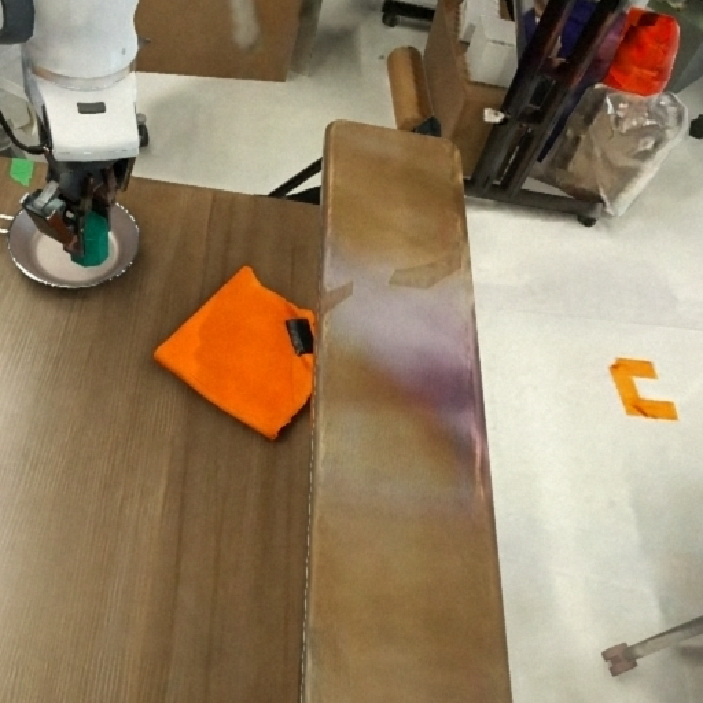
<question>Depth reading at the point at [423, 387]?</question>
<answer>Approximately 71.0 centimetres.</answer>
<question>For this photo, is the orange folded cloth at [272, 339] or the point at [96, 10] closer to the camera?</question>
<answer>Pretty sure it's the point at [96, 10].</answer>
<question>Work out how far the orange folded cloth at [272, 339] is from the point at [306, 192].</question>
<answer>Best guess: 24.3 centimetres.</answer>
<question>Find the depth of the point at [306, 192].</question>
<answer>The point at [306, 192] sits about 100.0 centimetres away.</answer>
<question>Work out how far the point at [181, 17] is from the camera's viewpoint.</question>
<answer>Around 200.8 centimetres.</answer>
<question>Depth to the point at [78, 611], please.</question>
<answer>Its depth is about 66.7 centimetres.</answer>
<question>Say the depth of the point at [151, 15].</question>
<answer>Close to 199.2 centimetres.</answer>
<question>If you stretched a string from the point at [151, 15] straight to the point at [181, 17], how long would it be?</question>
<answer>About 7.3 centimetres.</answer>
